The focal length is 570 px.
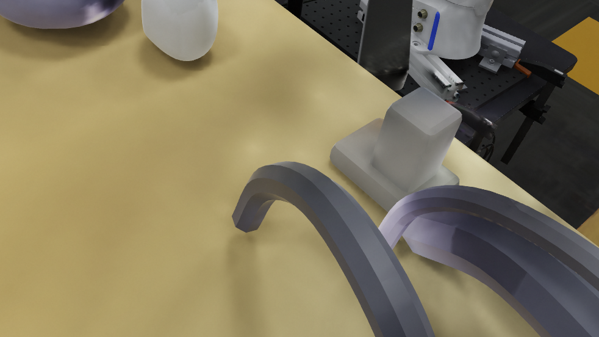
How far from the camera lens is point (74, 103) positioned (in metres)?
0.15

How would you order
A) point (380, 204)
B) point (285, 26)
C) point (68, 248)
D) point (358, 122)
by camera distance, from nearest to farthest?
point (68, 248) < point (380, 204) < point (358, 122) < point (285, 26)

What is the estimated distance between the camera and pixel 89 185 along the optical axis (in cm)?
13.6

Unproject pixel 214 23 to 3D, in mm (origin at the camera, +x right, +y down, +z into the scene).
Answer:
(-25, -42, 164)

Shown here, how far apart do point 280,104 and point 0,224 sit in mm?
79

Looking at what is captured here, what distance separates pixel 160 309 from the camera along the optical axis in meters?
0.12

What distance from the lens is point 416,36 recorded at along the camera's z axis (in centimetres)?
109.2

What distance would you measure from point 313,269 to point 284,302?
1.1cm

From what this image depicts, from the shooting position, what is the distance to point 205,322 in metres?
0.12

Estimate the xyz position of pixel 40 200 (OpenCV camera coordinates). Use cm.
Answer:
(-6.0, 0.7, 13.1)

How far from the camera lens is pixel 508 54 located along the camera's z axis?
113.6cm

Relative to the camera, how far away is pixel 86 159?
0.462 ft

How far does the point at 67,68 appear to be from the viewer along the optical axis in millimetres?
162

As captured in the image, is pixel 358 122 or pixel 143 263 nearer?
pixel 143 263

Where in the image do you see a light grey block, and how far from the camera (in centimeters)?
(417, 158), 13.1 centimeters

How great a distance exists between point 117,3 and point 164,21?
2.4 cm

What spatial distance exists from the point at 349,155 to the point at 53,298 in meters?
0.08

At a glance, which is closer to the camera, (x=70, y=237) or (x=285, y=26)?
(x=70, y=237)
